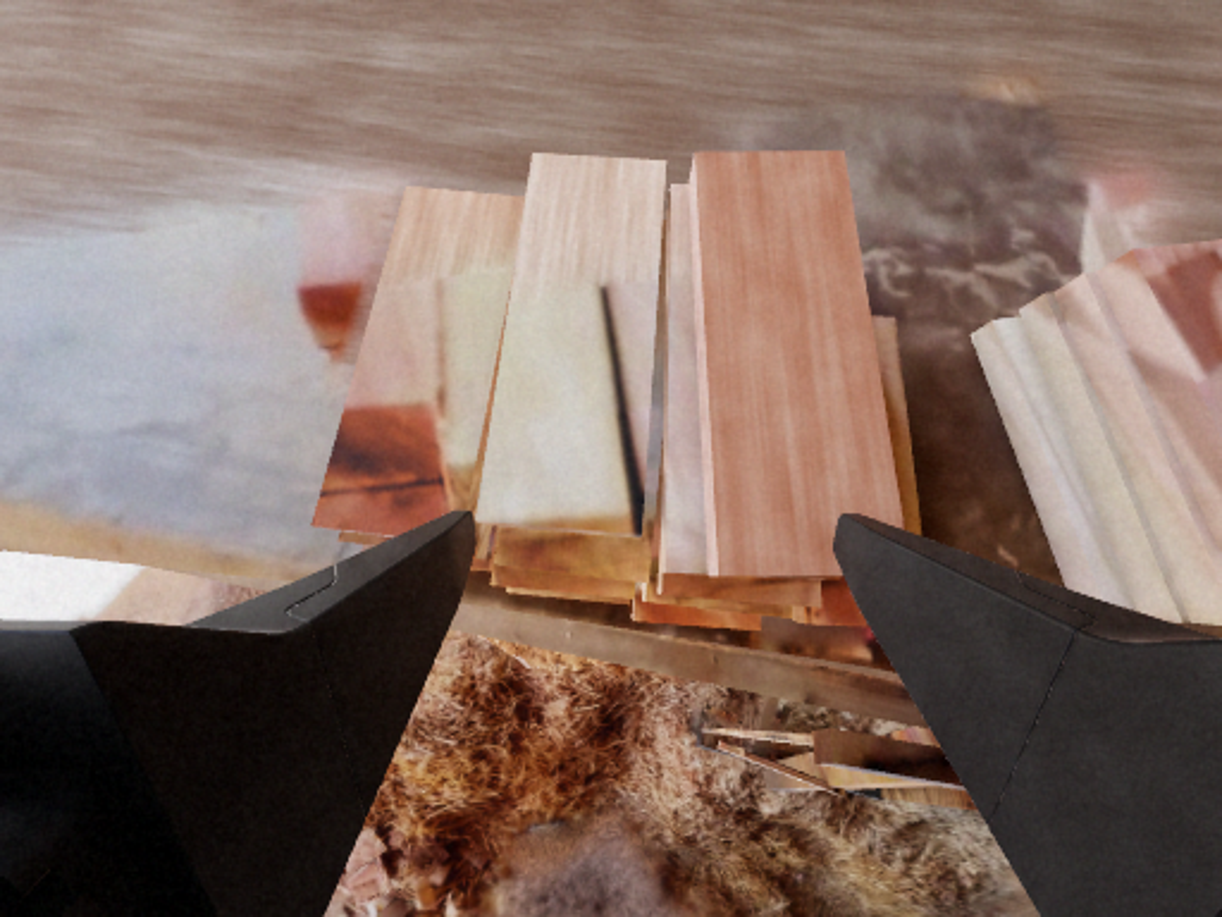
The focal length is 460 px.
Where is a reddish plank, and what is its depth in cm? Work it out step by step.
Pixel: (772, 426)
Edges: (697, 367), (878, 358)
Size in the image = sqrt((878 - 697)^2 + (367 - 358)^2) = 181 px
Actual size ≈ 7.5 cm
Distance = focal length * actual size / size in the image = 460 * 7.5 / 181 = 19.1 cm
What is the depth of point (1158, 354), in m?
0.243
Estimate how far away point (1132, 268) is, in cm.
25.0
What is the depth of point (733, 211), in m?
0.211
